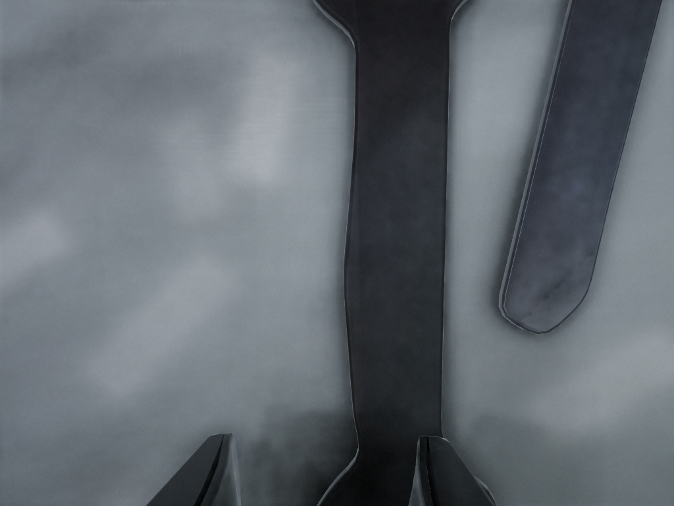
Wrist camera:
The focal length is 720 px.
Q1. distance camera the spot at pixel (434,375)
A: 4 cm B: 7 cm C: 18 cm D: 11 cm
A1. D

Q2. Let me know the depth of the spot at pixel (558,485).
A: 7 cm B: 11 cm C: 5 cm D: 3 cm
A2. B

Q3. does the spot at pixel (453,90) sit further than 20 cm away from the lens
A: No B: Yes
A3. A

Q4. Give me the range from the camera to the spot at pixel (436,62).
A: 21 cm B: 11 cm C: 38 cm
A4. B

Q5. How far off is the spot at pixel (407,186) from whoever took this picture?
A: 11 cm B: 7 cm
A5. A

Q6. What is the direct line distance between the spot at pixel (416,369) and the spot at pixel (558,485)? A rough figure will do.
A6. 3 cm

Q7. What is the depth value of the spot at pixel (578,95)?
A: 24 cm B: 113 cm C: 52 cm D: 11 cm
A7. D

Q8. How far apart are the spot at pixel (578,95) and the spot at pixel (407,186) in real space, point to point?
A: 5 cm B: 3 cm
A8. B

